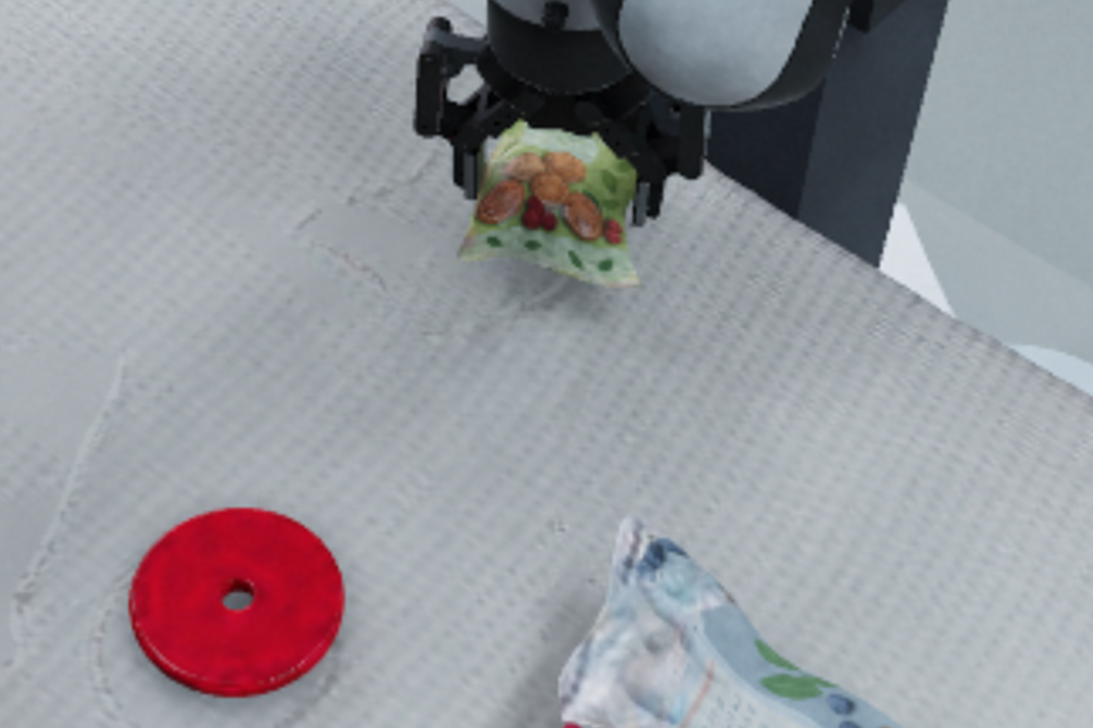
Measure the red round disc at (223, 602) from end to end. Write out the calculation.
Actual span ≈ 9.7 cm
Endpoints: (128, 602), (344, 602)
Span in pixels = 344 − 128 = 216 px
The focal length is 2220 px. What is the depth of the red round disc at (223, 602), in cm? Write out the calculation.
Depth = focal length × actual span ÷ span in pixels = 2220 × 9.7 ÷ 216 = 99.7 cm
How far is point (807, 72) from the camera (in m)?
0.83
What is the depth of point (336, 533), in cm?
104.1
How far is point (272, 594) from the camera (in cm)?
100.7
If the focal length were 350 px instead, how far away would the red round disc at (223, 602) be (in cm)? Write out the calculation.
Depth = focal length × actual span ÷ span in pixels = 350 × 9.7 ÷ 216 = 15.7 cm
